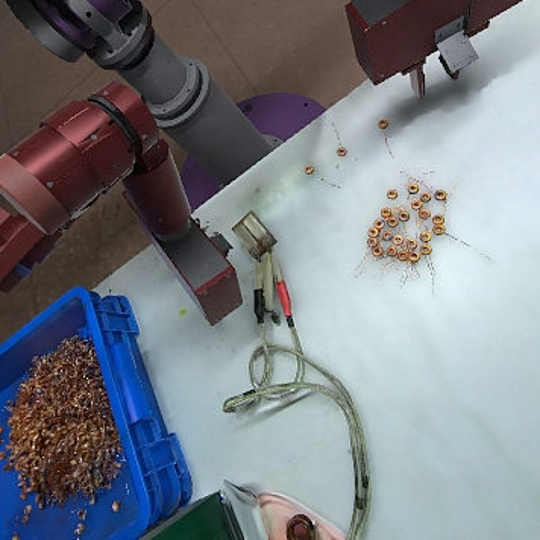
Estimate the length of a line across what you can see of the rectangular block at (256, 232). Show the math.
Actual span: about 4.3 cm
Endpoints: (242, 245), (265, 226)
Span in pixels = sqrt((265 - 242)^2 + (245 - 226)^2) = 30 px
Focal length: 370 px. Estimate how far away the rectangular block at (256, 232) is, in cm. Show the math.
Depth = focal length * actual span / span in pixels = 370 * 4.3 / 30 = 53.0 cm
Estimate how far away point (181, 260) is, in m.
0.353
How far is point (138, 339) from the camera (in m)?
0.596
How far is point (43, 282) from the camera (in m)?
1.835
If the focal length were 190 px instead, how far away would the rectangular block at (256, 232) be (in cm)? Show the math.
Depth = focal length * actual span / span in pixels = 190 * 4.3 / 30 = 27.2 cm
